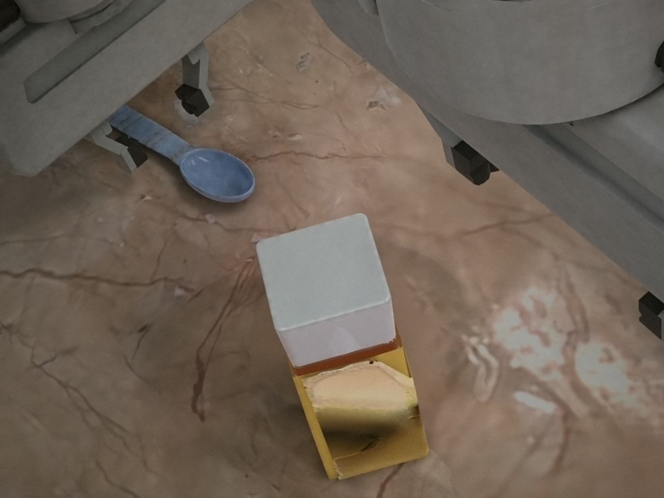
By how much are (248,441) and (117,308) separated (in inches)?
5.10

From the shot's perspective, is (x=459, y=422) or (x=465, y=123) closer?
(x=465, y=123)

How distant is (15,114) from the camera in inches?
30.86

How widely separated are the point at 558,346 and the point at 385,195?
153 mm

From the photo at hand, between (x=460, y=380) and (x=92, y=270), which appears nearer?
(x=460, y=380)

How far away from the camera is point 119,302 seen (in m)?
0.826

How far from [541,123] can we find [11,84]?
503 millimetres

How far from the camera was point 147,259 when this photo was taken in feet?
2.764

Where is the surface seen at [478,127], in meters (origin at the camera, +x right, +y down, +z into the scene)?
(0.044, -0.036, 0.409)

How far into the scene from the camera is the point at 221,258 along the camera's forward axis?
0.833 meters

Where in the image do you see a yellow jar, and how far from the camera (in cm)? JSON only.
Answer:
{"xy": [348, 392], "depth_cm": 66.5}

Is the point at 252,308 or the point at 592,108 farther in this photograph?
the point at 252,308

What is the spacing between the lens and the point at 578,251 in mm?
792

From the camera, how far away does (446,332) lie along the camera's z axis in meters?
0.774

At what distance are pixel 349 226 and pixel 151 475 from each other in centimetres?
20.1

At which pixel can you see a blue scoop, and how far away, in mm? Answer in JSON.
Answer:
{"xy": [192, 161], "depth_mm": 877}

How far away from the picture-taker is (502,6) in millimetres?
301

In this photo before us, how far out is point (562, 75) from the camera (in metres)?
0.319

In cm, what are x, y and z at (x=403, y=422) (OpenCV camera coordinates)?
(3.6, 8.8, 69.7)
